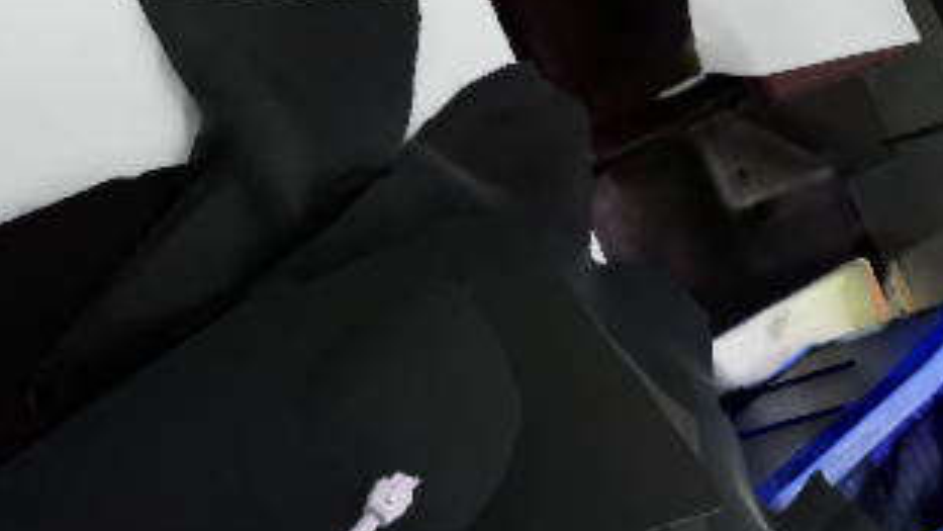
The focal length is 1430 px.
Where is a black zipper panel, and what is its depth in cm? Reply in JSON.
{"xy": [416, 377], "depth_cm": 35.0}
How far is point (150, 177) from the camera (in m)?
0.36
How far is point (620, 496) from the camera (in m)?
0.36
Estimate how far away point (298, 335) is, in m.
0.34
